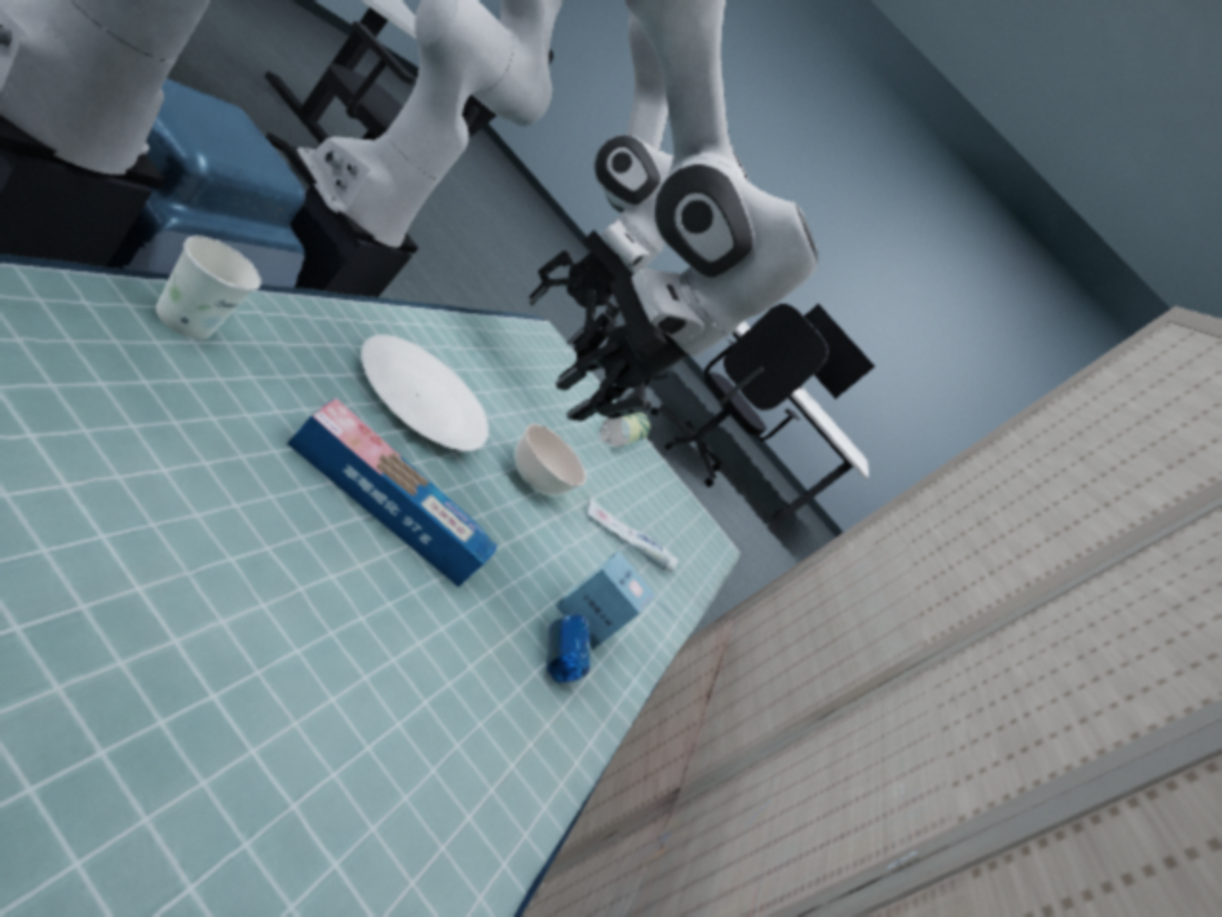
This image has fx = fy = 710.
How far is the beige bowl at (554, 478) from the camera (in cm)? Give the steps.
True span: about 10.5 cm
Edges: (520, 437), (572, 489)
Apparent span = sqrt((572 - 520)^2 + (489 - 437)^2) = 74 px
Distance = focal length * true span / apparent span = 710 * 10.5 / 74 = 100.7 cm
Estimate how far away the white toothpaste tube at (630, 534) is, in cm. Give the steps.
True span: about 16.9 cm
Edges: (588, 502), (668, 563)
Apparent span = sqrt((668 - 588)^2 + (563 - 502)^2) = 101 px
Distance = focal length * true span / apparent span = 710 * 16.9 / 101 = 118.8 cm
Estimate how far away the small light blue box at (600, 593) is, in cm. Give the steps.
True span: about 7.5 cm
Edges: (586, 575), (624, 624)
Apparent span = sqrt((624 - 586)^2 + (624 - 575)^2) = 62 px
Distance = focal length * true span / apparent span = 710 * 7.5 / 62 = 85.9 cm
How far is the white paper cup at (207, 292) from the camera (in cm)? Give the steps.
True span: about 10.2 cm
Edges: (186, 335), (230, 246)
Apparent span = sqrt((230 - 186)^2 + (335 - 246)^2) = 99 px
Distance = focal length * true span / apparent span = 710 * 10.2 / 99 = 73.2 cm
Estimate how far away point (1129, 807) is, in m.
0.618
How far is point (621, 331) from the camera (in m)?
0.847
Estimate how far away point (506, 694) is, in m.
0.711
